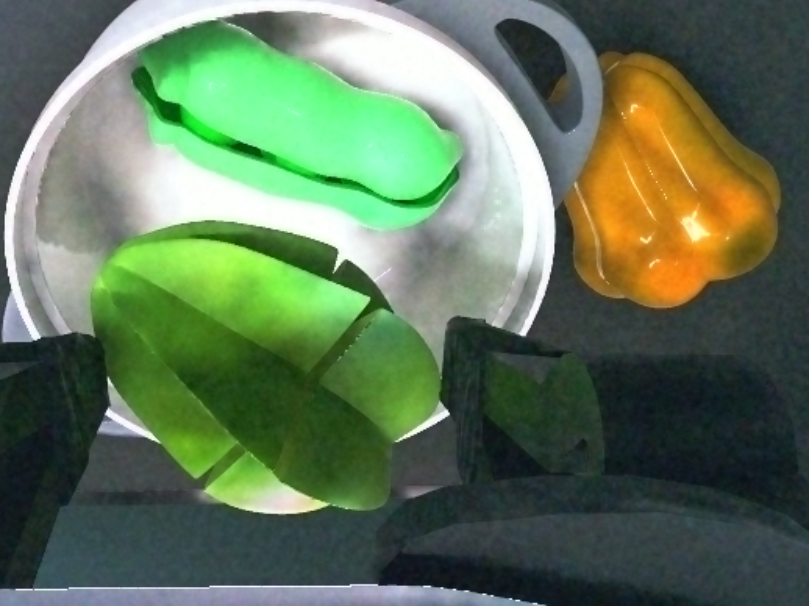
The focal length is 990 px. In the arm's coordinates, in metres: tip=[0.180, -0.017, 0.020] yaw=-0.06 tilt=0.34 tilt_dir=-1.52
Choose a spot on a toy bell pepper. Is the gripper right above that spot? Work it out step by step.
Toy bell pepper: at (694, 185)
Going straight down, the gripper lands at: (276, 324)
Gap right in the image ~ 0.096 m
Gap up in the image ~ 0.002 m
Image right, in the arm's axes = (cos(yaw), sin(yaw)) = (cos(-0.06), sin(-0.06)) = (0.998, -0.060)
Image up, in the arm's axes = (-sin(yaw), cos(yaw)) = (0.060, 0.998)
Move = gap right * image right + gap up * image up = 0.096 * (0.998, -0.060) + 0.002 * (0.060, 0.998) = (0.096, -0.004) m
Target = tip + move = (0.180, -0.017) + (0.096, -0.004) = (0.276, -0.021) m
Distance to move = sqrt(0.096**2 + (-0.004)**2) = 0.096 m
Lined up (within 0.02 m)? 0.096 >= 0.02, so no
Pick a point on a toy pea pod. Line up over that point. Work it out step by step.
Toy pea pod: at (380, 127)
Going straight down, the gripper lands at: (276, 324)
Gap right in the image ~ 0.025 m
Gap up in the image ~ 0.013 m
Image right, in the arm's axes = (cos(yaw), sin(yaw)) = (cos(-0.06), sin(-0.06)) = (0.998, -0.060)
Image up, in the arm's axes = (-sin(yaw), cos(yaw)) = (0.060, 0.998)
Move = gap right * image right + gap up * image up = 0.025 * (0.998, -0.060) + 0.013 * (0.060, 0.998) = (0.026, 0.011) m
Target = tip + move = (0.180, -0.017) + (0.026, 0.011) = (0.206, -0.006) m
Distance to move = sqrt(0.026**2 + 0.011**2) = 0.028 m
Lined up before moving (within 0.02 m)? 0.028 >= 0.02, so no
